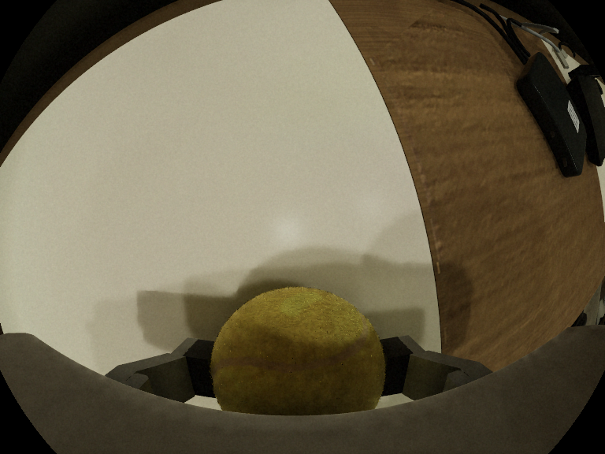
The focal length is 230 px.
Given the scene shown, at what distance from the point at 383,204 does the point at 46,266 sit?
0.272 m

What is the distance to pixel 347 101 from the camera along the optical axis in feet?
0.377

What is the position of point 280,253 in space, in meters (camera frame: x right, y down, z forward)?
(-0.011, 0.013, 0.113)

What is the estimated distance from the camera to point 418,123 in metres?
0.115

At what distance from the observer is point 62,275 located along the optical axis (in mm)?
110

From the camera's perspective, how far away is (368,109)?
0.115m

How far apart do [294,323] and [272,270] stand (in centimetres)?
5.6

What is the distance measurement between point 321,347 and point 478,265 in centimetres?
12.3

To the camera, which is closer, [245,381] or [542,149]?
[245,381]

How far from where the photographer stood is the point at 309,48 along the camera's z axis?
0.115 m

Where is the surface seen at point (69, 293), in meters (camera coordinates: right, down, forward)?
(-0.184, 0.053, 0.110)

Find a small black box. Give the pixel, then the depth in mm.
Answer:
[526,92], 108 mm

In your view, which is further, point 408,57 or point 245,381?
point 408,57

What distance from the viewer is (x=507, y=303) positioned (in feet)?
0.376

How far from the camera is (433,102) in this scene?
116mm

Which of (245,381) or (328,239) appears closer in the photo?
(245,381)

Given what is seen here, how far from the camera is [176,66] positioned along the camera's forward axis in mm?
114

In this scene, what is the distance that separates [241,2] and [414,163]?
0.587 ft
